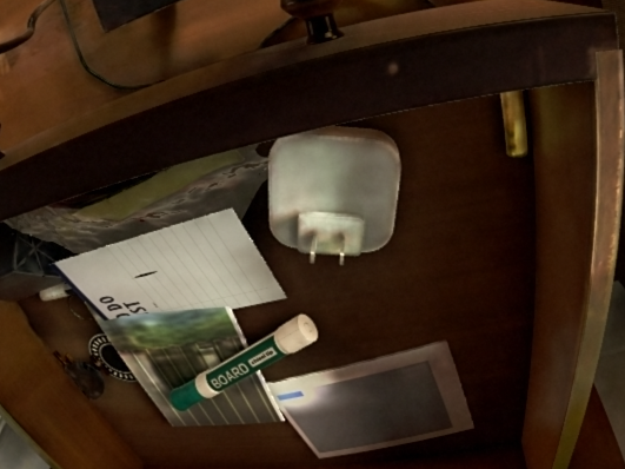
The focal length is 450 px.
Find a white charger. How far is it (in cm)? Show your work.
Position in the image: (331, 189)
Edges: (268, 195), (397, 195)
Size in pixels = 397 - 268 = 129 px
Real size ~ 5.8 cm
Distance = focal length * real size / size in pixels = 450 * 5.8 / 129 = 20.2 cm
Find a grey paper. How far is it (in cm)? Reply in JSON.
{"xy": [330, 402], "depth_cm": 30.0}
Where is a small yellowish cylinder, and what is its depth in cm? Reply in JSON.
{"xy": [514, 111], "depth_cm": 17.4}
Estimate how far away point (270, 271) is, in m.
0.237
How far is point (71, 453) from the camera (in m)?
0.311
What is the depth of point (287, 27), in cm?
68.3
